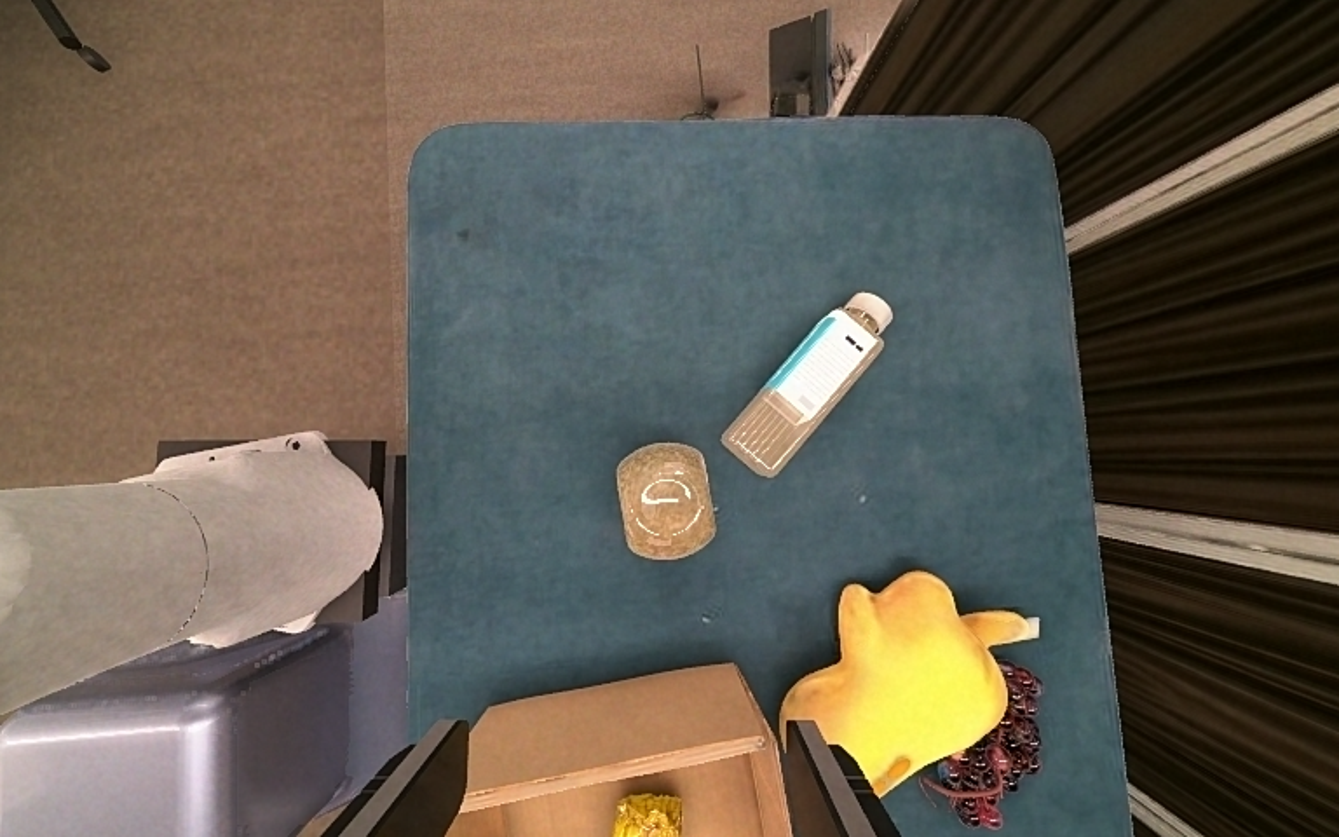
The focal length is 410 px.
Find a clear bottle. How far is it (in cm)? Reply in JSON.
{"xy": [790, 387], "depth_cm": 37.7}
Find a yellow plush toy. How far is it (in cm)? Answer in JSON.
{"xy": [928, 705], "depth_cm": 32.3}
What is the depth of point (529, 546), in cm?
41.6
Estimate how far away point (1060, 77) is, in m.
0.58
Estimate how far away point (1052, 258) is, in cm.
44.8
